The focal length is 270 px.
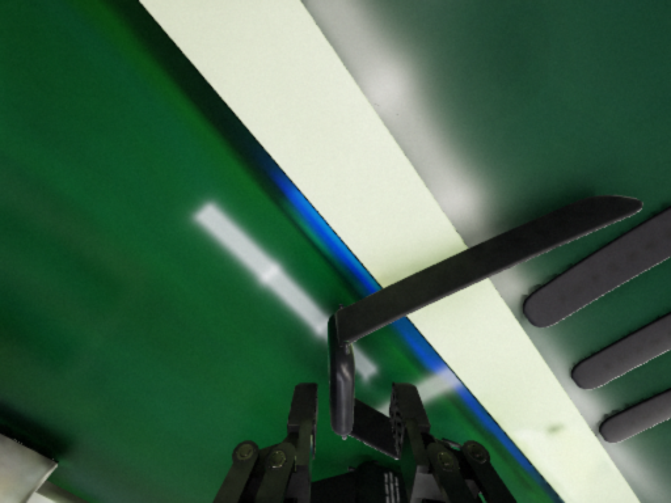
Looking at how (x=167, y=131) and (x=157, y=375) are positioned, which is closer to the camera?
(x=167, y=131)

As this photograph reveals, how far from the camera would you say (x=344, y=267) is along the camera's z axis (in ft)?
0.411

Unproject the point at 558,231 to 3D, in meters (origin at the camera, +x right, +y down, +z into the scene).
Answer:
(0.082, -0.007, 0.100)

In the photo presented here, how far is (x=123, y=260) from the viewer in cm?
12.3

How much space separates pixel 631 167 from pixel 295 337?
6.30 inches

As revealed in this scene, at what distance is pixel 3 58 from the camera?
9.5 centimetres

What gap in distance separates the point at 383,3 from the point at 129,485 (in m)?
0.295

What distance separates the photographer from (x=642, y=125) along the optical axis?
4.05 inches

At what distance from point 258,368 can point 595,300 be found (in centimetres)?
17.0

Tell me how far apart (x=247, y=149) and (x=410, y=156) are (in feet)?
0.209

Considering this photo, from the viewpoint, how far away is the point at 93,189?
11.2 centimetres

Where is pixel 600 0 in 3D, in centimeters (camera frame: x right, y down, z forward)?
(8.6, -8.2, 8.9)

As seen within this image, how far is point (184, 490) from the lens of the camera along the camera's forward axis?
7.23 inches

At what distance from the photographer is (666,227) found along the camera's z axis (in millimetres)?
114

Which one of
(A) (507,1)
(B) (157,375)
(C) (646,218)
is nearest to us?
(A) (507,1)

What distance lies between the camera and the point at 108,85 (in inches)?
3.88

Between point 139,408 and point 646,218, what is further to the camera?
point 139,408
